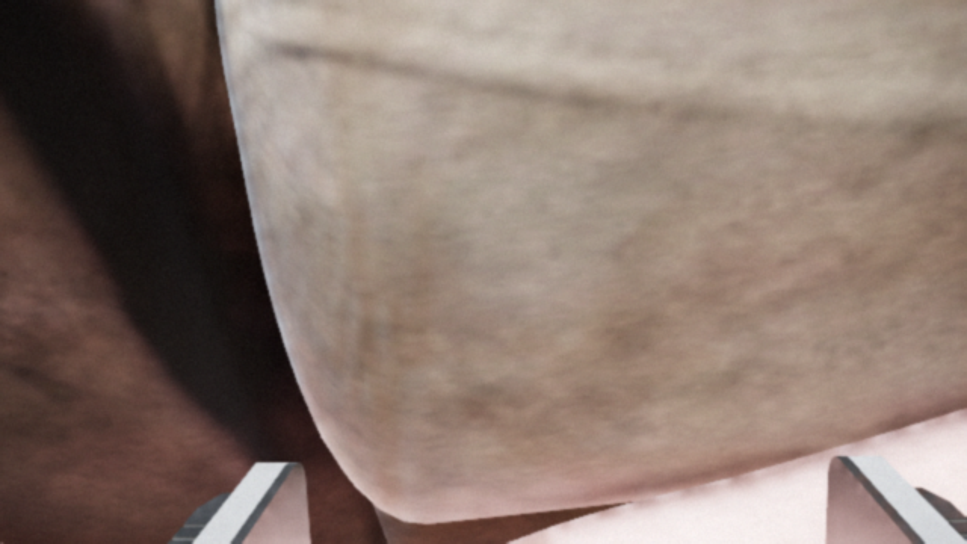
quick check: the spot at (x=272, y=457) left or right of the tool tip
Tell me briefly.
Left, as far as I can tell.
Say whether I should move up or down, in my camera's view, to point at the spot at (x=6, y=151). Tell me briefly.
In the picture, up.
distance gripper fingertips→the spot at (x=70, y=212)? Tell me briefly.
Approximately 10.2 centimetres.
Say whether the arm needs to shift left or right to align with the spot at (x=6, y=151). Tell me briefly.
Left.
Along the gripper's forward direction, how far do the fingertips have left to the spot at (x=272, y=457)? Answer in a sentence.
That'd be 7.9 centimetres.
